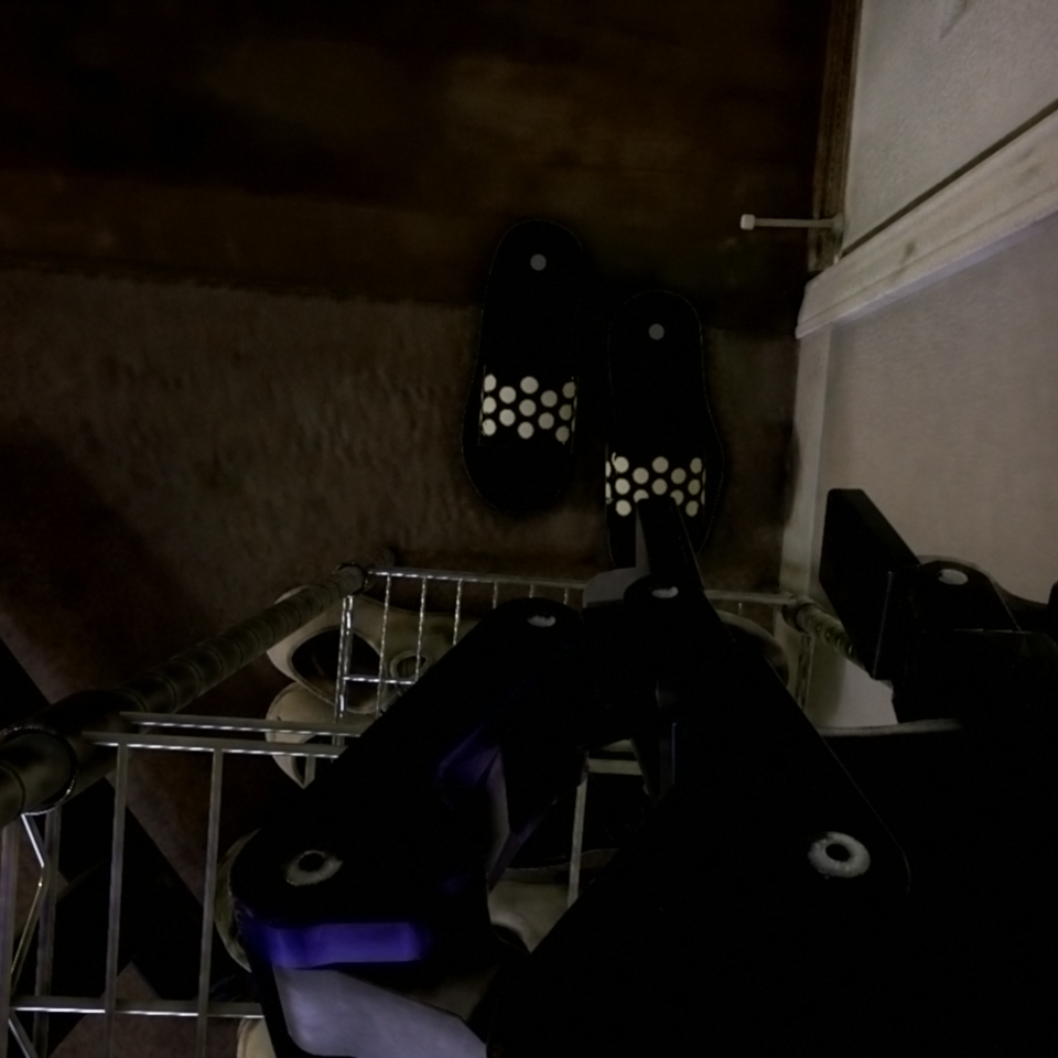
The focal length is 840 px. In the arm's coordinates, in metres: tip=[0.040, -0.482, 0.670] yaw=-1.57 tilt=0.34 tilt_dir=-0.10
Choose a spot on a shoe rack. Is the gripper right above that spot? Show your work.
Shoe rack: pixel (65, 759)
Where the gripper would land: (587, 480)
Gap right in the picture ≈ -0.196 m
Gap up in the picture ≈ -0.069 m
Picture right, in the arm's axes = (cos(yaw), sin(yaw)) = (cos(-1.57), sin(-1.57)) = (0.001, -1.000)
Picture up, in the arm's axes = (-sin(yaw), cos(yaw)) = (1.000, 0.001)
Move = gap right × picture right + gap up × picture up = -0.196 × (0.001, -1.000) + (-0.069) × (1.000, 0.001) = (-0.069, 0.196) m
Target = tip + move = (0.040, -0.482) + (-0.069, 0.196) = (-0.029, -0.286) m
Distance to move = √((-0.069)² + 0.196²) = 0.208 m
Lined up (within 0.02 m)? 0.208 ≥ 0.02, so no
